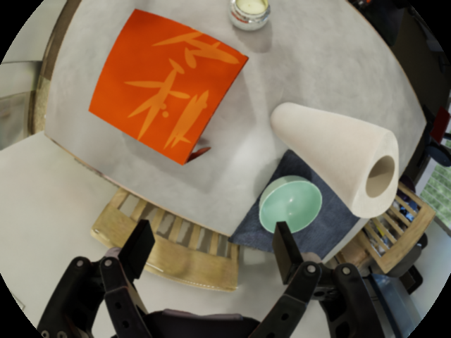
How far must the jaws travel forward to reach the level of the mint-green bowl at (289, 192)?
262 mm.
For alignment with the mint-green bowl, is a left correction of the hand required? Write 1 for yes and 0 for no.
0
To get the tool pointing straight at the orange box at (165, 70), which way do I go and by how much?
Left by 78 mm, up by 139 mm.
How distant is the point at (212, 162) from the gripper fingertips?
268 mm.
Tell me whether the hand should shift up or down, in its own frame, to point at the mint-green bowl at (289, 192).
Down.
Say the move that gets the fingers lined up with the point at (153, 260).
Left by 175 mm, down by 270 mm.
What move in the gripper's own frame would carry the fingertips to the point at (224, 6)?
Right by 7 mm, up by 307 mm, forward by 242 mm.
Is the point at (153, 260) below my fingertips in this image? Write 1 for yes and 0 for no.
1.
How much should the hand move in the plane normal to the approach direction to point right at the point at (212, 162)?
Left by 20 mm, down by 42 mm.
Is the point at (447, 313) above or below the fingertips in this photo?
Below.
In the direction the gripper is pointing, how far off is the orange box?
149 mm.
